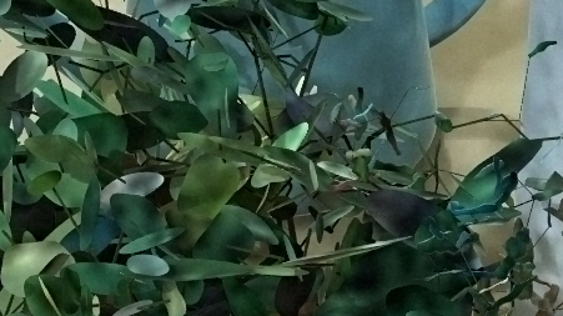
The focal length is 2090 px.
### Compare the surface at column 513, row 257 with the surface at column 435, row 134: which one is closer to the camera?
The surface at column 513, row 257

### Compare the surface at column 457, row 267 with the surface at column 553, row 100: which one is closer to the camera?
The surface at column 457, row 267

### Estimate the camera's range to the surface at column 69, row 136. Write numbers in words.
Six hundred thirty-three millimetres

### What distance separates the surface at column 332, row 130 from the camera? Write numbers in words.
Six hundred sixty-one millimetres

### What's the depth of the surface at column 83, row 171 in this frame? Write numbers in words.
Six hundred thirty millimetres

